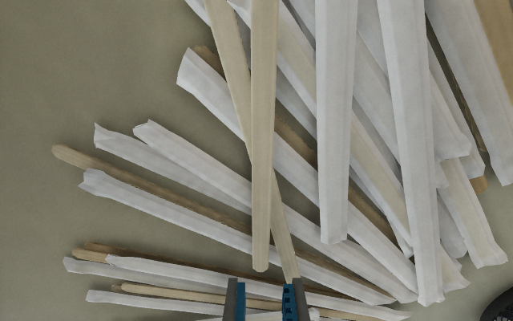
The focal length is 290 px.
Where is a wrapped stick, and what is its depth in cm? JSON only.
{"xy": [380, 186], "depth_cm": 10.1}
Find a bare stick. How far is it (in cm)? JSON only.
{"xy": [266, 65], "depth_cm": 7.8}
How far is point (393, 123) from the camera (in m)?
0.088
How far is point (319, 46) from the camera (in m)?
0.076
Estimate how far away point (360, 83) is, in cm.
8.2
